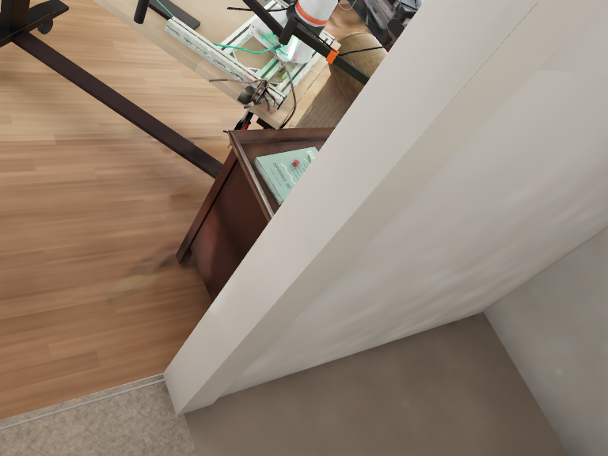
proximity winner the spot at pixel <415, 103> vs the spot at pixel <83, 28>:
The spot at pixel <415, 103>.
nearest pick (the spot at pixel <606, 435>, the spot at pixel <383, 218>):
The spot at pixel <383, 218>.
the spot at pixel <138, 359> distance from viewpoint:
188 centimeters.
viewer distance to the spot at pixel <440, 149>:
93 centimeters.
